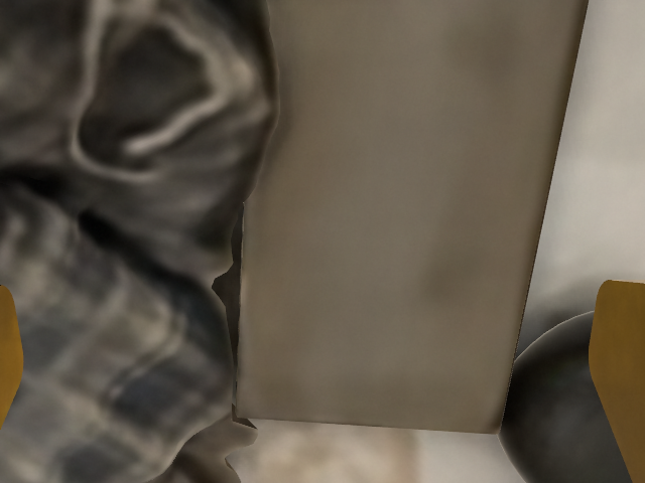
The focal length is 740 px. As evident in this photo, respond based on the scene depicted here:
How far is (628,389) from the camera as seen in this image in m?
0.096

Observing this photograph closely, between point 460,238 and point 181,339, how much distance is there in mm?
66

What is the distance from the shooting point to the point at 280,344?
0.167 metres

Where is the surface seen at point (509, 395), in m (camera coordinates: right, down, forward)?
(0.045, 0.037, 0.176)

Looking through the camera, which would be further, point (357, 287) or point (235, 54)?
point (357, 287)

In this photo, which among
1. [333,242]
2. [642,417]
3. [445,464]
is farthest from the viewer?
[445,464]

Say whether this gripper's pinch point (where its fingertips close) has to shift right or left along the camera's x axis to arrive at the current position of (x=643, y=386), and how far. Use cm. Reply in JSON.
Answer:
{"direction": "right", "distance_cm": 4.2}

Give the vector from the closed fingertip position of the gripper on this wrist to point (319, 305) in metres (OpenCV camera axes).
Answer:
(0.001, 0.001, 0.057)

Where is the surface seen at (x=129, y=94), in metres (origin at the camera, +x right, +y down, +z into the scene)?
(-0.037, -0.028, 0.141)

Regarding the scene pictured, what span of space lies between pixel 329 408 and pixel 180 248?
5.1 cm

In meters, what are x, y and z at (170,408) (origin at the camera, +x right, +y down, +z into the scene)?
(-0.036, 0.039, 0.174)

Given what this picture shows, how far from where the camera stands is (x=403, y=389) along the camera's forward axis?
17.0 cm

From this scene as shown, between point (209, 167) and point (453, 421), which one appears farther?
point (453, 421)

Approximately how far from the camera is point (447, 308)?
16.4cm

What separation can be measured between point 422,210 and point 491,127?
0.022m

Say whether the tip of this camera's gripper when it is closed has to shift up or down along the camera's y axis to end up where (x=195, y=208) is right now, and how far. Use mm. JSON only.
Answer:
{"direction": "up", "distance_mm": 20}

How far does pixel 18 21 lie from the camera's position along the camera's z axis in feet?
0.418

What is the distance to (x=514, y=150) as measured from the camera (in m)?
0.152

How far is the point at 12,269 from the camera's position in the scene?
0.153 meters

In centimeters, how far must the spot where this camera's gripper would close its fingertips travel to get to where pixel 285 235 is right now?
5.5

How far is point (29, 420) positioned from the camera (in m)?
0.173

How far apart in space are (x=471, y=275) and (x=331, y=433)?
0.223 ft

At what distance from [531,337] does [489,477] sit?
0.144 ft

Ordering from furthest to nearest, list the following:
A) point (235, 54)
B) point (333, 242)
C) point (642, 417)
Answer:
point (333, 242) → point (235, 54) → point (642, 417)

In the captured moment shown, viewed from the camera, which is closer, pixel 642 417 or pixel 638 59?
pixel 642 417

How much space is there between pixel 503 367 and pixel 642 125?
2.60 inches

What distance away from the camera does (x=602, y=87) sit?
0.171 metres
